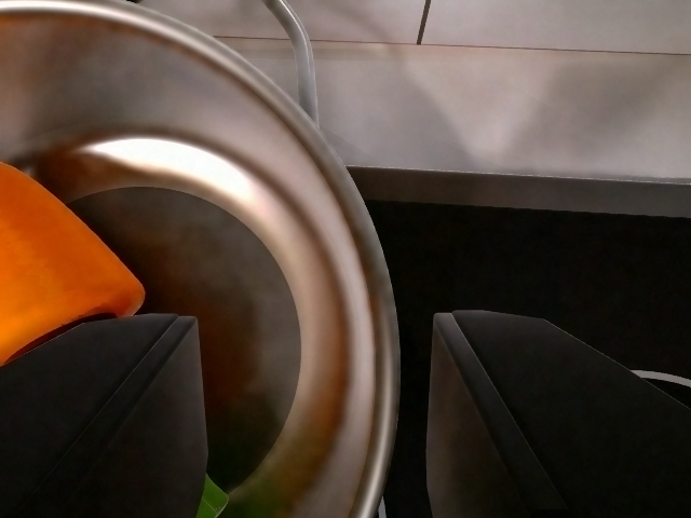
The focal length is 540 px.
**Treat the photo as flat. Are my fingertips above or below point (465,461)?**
above

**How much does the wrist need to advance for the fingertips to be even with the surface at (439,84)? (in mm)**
90 mm

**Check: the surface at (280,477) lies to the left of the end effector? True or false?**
true

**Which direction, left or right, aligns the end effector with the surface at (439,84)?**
right

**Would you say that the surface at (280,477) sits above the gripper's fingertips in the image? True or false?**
false

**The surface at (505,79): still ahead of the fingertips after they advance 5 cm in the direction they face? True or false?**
true

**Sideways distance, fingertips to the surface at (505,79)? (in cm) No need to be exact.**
right: 5 cm

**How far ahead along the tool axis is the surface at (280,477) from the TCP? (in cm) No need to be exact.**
4 cm

